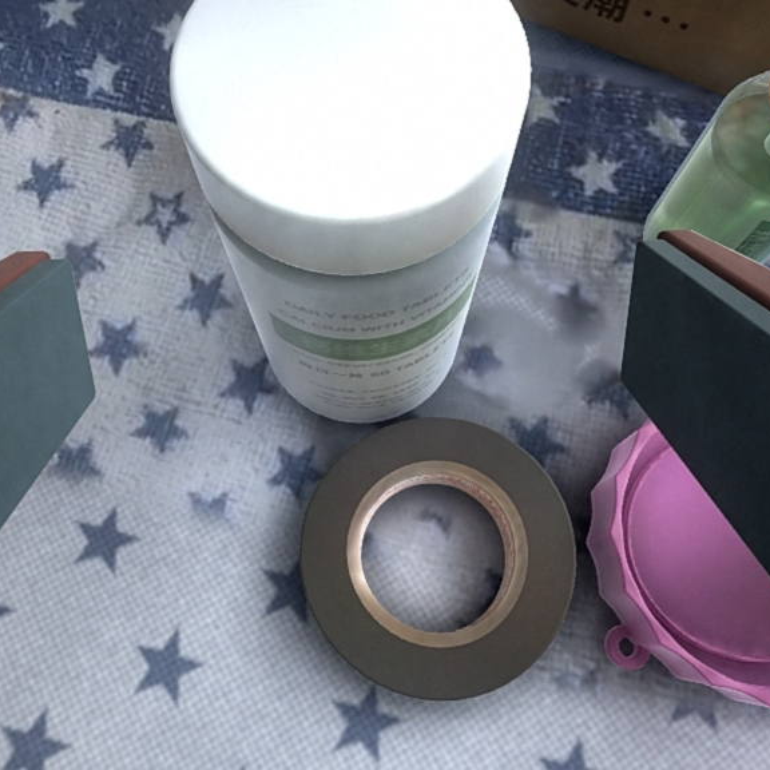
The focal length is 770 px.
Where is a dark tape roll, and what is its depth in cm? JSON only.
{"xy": [392, 447], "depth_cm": 17.6}
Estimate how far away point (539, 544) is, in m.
0.168
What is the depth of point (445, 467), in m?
0.174
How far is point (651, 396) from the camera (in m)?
0.092
